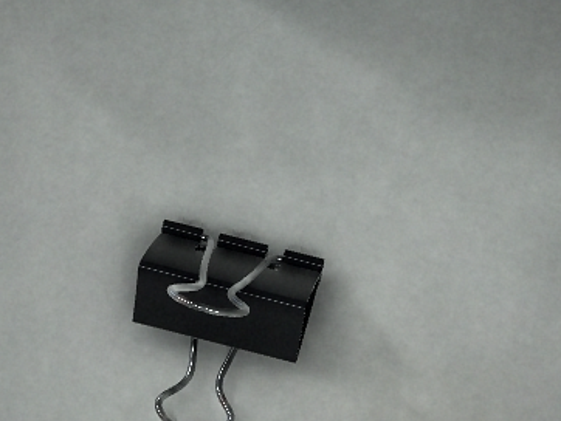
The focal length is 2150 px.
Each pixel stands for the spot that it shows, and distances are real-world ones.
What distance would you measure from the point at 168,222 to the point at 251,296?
2.9 centimetres

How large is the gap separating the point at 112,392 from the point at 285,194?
5.5 cm

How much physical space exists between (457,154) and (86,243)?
0.078 m

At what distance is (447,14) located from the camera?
456 millimetres

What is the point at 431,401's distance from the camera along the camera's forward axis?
41.3 cm

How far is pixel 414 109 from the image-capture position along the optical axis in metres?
0.445

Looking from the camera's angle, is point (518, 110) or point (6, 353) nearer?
point (6, 353)

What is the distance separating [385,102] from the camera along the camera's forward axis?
44.5cm

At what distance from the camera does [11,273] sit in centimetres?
42.5

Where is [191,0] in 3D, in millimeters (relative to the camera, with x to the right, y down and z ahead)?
(-19, -45, 457)

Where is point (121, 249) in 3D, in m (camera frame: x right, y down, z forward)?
(-0.032, 0.008, 0.428)

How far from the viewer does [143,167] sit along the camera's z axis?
1.433ft

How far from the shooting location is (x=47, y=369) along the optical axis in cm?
41.5

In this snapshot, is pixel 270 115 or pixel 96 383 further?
pixel 270 115

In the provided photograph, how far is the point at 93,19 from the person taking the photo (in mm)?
454

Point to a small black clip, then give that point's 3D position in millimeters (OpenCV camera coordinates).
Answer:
[247, 294], at (-6, 16, 405)

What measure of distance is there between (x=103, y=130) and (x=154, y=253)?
1.59 inches
